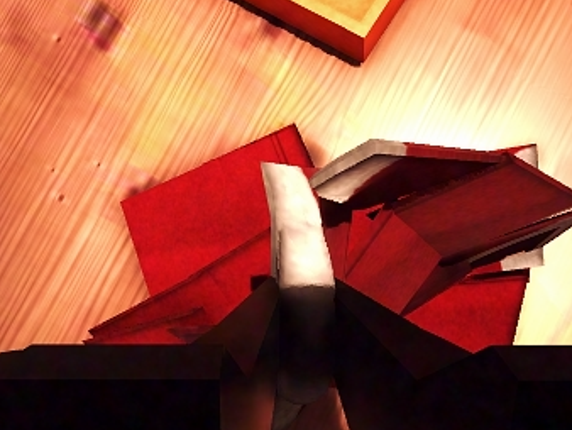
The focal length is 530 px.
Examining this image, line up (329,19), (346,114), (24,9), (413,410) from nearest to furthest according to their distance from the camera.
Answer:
(413,410) < (329,19) < (346,114) < (24,9)

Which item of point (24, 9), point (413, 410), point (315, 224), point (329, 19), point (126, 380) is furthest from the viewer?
point (24, 9)

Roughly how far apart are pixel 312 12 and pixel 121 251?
0.712ft

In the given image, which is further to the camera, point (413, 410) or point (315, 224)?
point (315, 224)

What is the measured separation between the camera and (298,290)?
0.113 metres

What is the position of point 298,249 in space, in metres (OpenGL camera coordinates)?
(0.003, -0.008, -0.117)

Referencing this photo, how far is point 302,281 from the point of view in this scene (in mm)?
114

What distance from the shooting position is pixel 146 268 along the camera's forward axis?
1.180 ft

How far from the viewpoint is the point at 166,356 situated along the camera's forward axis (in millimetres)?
54

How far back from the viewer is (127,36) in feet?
1.343

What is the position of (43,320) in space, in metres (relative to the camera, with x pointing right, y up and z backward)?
(-0.180, -0.078, -0.383)

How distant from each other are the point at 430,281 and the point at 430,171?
0.423ft

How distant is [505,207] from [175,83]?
270 mm

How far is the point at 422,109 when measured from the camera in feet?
1.215

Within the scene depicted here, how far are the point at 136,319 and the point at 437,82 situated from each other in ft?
0.838

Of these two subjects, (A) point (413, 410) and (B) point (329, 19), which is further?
(B) point (329, 19)

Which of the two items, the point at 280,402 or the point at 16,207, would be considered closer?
the point at 280,402

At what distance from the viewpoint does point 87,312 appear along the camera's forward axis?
379mm

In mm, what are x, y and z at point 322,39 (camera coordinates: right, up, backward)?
(26, 129, -383)

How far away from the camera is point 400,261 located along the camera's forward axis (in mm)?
224

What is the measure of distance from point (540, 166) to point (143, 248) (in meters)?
0.273

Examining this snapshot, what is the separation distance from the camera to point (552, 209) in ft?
0.752

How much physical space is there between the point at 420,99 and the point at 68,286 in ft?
0.949
